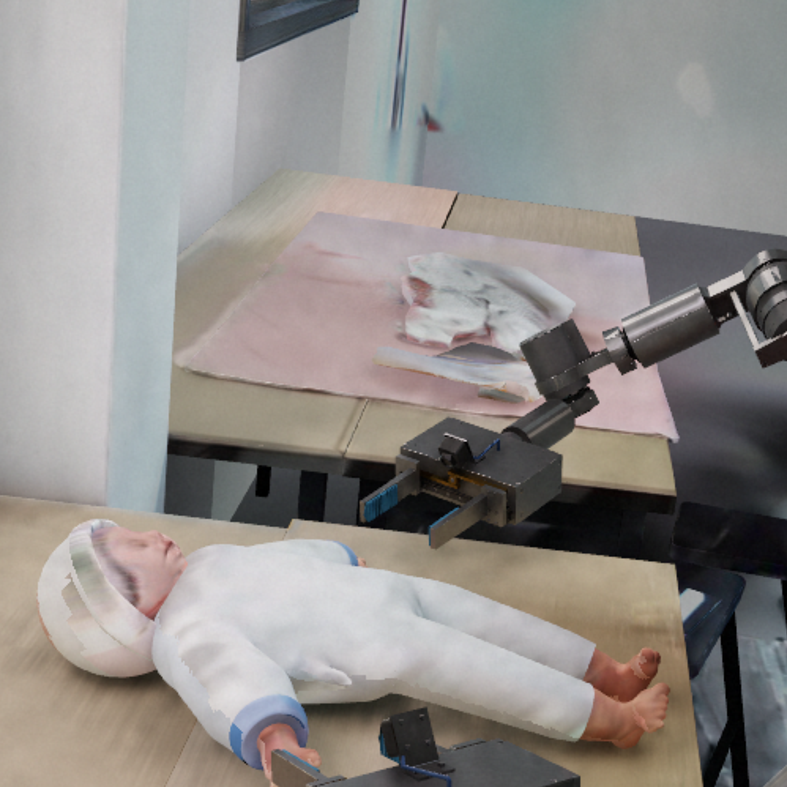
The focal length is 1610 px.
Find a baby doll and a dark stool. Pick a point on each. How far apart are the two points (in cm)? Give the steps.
Baby doll: at (243, 633), depth ≈ 122.9 cm
Dark stool: at (716, 579), depth ≈ 250.9 cm
Difference in the image plane ≈ 50.6 cm
Depth difference = 250.9 - 122.9 = 128.0 cm
Distance = sqrt(difference in the image plane^2 + depth difference^2) = sqrt(50.6^2 + 128.0^2) = 137.6 cm
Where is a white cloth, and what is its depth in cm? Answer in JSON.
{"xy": [470, 360], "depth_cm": 229.4}
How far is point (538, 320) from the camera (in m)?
2.532
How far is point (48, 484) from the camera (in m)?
1.627
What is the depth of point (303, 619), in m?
1.246
